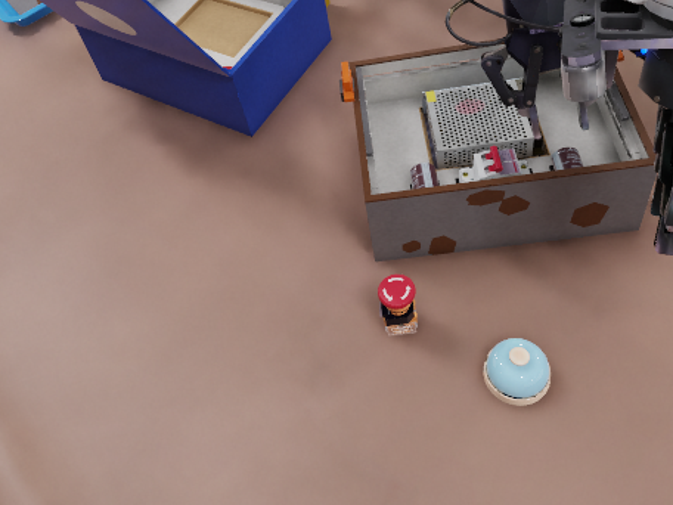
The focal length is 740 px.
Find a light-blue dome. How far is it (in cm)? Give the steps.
Position in the image: (518, 362)
Opposite edges: (517, 338), (517, 406)
Apparent size = 406 − 338 = 68 px
Real size ≈ 6.6 cm
Depth = focal length × real size / apparent size = 740 × 6.6 / 68 = 71.8 cm
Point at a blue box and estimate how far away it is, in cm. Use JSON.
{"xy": [188, 50], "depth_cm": 91.3}
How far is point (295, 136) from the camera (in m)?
1.034
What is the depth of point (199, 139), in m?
1.066
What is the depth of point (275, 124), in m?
1.056
